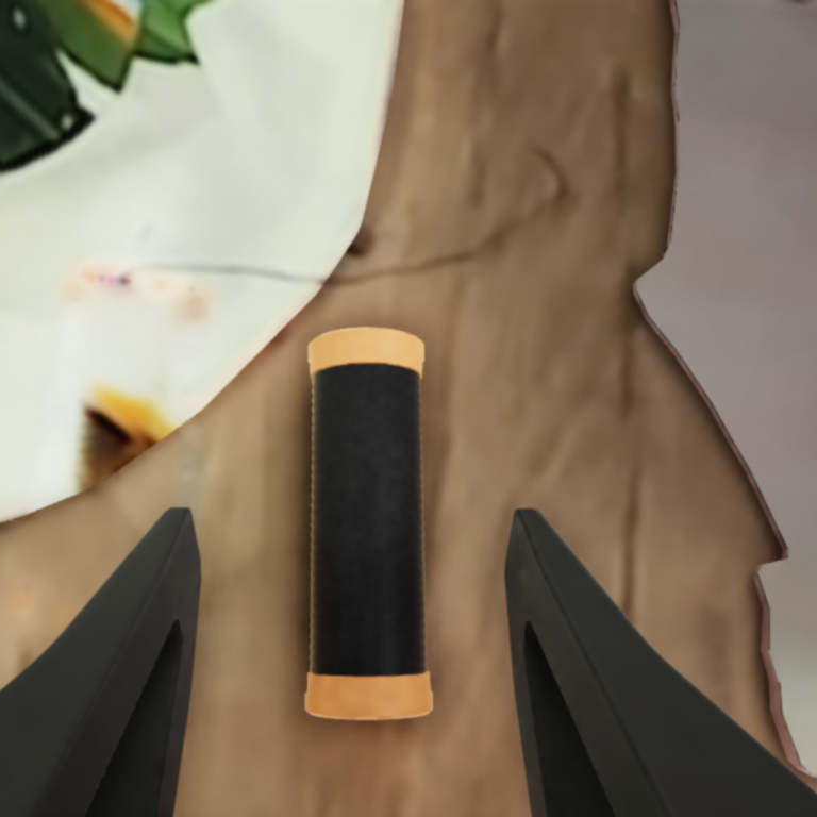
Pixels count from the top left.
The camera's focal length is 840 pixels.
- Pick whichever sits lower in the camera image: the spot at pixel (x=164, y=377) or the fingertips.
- The fingertips are lower in the camera image.
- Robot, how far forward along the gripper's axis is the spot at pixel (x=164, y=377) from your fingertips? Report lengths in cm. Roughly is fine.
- I'd say 3 centimetres.
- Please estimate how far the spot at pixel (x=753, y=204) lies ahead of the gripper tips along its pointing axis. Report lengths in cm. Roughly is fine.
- Approximately 6 centimetres.
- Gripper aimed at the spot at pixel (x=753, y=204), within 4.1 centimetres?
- No
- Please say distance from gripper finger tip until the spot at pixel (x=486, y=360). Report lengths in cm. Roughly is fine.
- About 4 centimetres straight-line.
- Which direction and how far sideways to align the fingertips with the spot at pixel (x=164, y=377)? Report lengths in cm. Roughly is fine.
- 3 centimetres left, approximately.
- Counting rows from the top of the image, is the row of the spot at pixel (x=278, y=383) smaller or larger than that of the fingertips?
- The row number is smaller for the spot at pixel (x=278, y=383).
